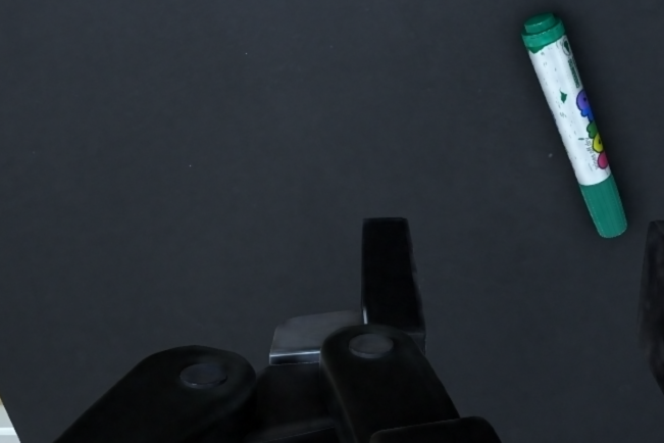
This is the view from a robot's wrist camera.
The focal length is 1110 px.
Question: Does the end effector need a leftward or rightward shift to align with the green white marker pen at pixel <553, 64>? Reply in plain English.
Answer: The lateral correction needed for the green white marker pen at pixel <553, 64> is to the right.

Question: How far is pixel <628, 207> from where the picture was taken? Reply in plain English.
Answer: The distance from the camera to pixel <628, 207> is 561 mm.

Question: what sideways move puts the gripper in line with pixel <628, 207>? Reply in plain English.
Answer: With respect to the gripper tips, the lateral displacement of pixel <628, 207> is 119 mm to the right.

Question: What's the remaining forward stroke to the green white marker pen at pixel <553, 64>? Reply in plain English.
Answer: The approach depth from the fingertips to the green white marker pen at pixel <553, 64> is about 339 mm.

